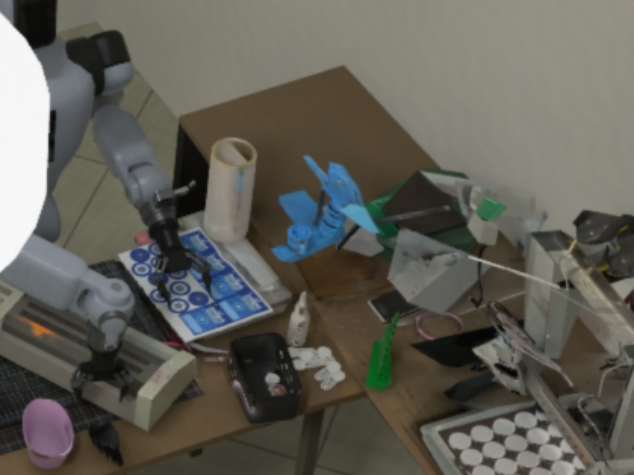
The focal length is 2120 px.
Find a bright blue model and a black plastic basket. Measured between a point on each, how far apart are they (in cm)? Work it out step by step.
Bright blue model: at (357, 232), depth ~ 474.1 cm
Black plastic basket: at (261, 412), depth ~ 438.9 cm
Difference across the image ~ 43.2 cm
Depth difference = 474.1 - 438.9 = 35.2 cm
Total distance = sqrt(difference across the image**2 + depth difference**2) = sqrt(43.2**2 + 35.2**2) = 55.7 cm
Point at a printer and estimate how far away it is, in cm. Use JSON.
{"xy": [546, 321], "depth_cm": 436.8}
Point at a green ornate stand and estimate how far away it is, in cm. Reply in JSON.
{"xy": [385, 380], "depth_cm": 449.3}
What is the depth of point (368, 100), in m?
5.209
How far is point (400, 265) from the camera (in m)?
4.671
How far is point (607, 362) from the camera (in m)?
4.544
